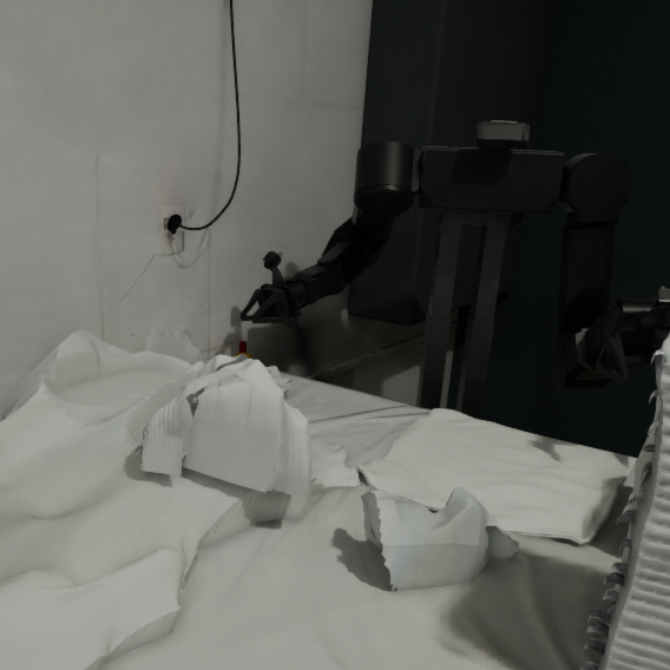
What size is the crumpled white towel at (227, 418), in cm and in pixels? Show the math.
Actual size ≈ 19.7 cm
Edge pixels: (161, 406), (310, 433)
Size in pixels = √((310 - 161)² + (433 - 406)²) = 151 px
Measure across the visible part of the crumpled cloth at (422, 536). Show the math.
Actual size ≈ 16.5 cm
Edge pixels: (371, 542), (501, 528)
Size in pixels = √((501 - 371)² + (542 - 528)²) = 131 px
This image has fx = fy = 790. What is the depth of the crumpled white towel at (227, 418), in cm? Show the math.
Distance from the camera = focal length × actual size / size in pixels = 790 × 19.7 / 151 = 103.1 cm
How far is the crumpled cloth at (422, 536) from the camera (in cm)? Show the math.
Distance from the camera = focal length × actual size / size in pixels = 790 × 16.5 / 131 = 99.5 cm
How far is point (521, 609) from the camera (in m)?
0.950
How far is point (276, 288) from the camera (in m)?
1.661
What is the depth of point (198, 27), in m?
1.511
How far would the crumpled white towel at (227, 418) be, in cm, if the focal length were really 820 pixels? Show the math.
Distance from the camera = focal length × actual size / size in pixels = 820 × 19.7 / 151 = 107.0 cm
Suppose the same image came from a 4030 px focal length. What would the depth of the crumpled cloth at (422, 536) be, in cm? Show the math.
Distance from the camera = focal length × actual size / size in pixels = 4030 × 16.5 / 131 = 507.6 cm
